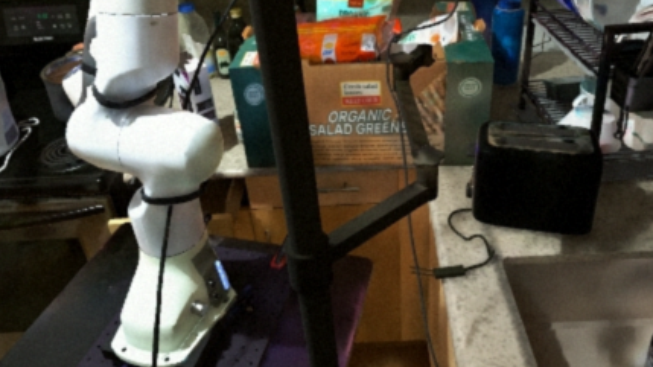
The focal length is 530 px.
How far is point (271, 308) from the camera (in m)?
0.979
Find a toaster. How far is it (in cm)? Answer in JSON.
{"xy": [545, 166], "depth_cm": 102.8}
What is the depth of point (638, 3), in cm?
124.2
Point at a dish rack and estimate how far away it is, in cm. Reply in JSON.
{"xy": [595, 122], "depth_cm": 111.5}
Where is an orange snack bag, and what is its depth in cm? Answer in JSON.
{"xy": [359, 35], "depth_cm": 117.1}
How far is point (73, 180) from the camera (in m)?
1.285
